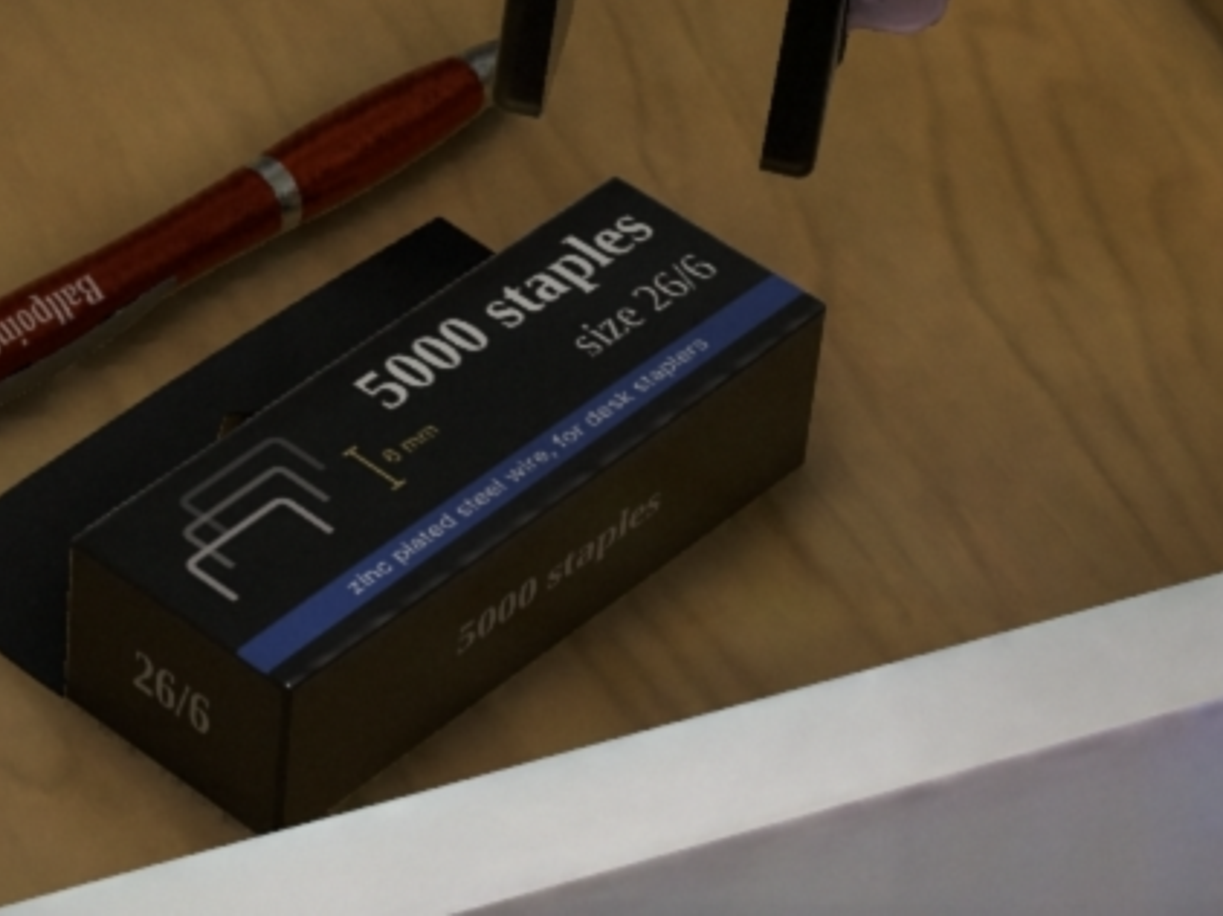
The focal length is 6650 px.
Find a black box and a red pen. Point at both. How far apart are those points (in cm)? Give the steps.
Black box: pixel (349, 511), depth ≈ 88.0 cm
Red pen: pixel (157, 250), depth ≈ 94.7 cm
Gap in the image plane ≈ 4.6 cm
Depth gap = 94.7 − 88.0 = 6.7 cm
Total distance = √(gap in the image plane² + depth gap²) = √(4.6² + 6.7²) = 8.1 cm
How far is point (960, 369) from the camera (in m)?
0.960
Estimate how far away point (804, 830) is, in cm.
74.5
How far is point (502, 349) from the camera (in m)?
0.907
